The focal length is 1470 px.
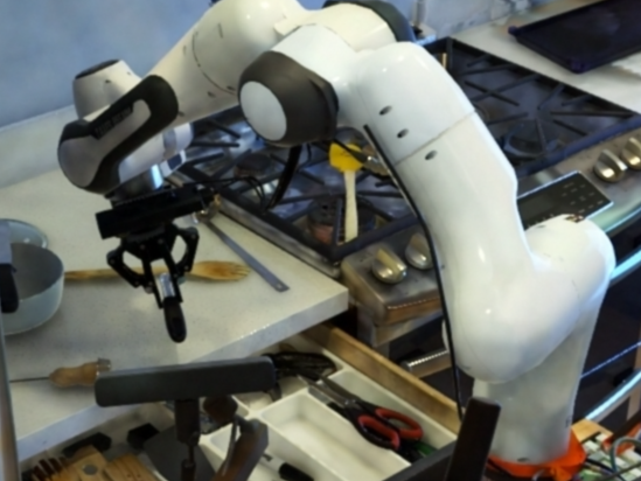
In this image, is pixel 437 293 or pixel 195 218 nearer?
pixel 437 293

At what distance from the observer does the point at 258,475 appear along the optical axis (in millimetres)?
2085

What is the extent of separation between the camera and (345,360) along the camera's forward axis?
2.259 meters

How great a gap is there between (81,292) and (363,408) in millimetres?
463

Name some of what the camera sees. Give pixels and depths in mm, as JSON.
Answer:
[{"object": "wooden utensil", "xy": [232, 273], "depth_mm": 2264}, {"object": "griddle", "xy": [615, 32], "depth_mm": 3136}]

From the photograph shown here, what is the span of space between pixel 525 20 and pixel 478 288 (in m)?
1.878

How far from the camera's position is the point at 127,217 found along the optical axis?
1924 millimetres

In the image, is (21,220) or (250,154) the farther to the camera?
(250,154)

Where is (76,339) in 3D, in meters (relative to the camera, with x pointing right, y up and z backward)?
(-0.351, -0.142, -2.108)

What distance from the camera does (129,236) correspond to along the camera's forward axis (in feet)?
6.636

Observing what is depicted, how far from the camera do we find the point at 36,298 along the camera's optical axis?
2083 mm

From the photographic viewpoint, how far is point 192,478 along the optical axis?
1.487 meters

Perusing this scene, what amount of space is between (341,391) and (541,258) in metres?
0.759

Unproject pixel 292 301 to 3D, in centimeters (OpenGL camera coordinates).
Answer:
(-4.2, -9.2, -220.2)

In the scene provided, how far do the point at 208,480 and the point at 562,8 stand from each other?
1.662m

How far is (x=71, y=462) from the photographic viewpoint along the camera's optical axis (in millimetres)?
2009

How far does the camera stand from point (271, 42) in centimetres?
159.5

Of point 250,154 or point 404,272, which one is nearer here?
point 404,272
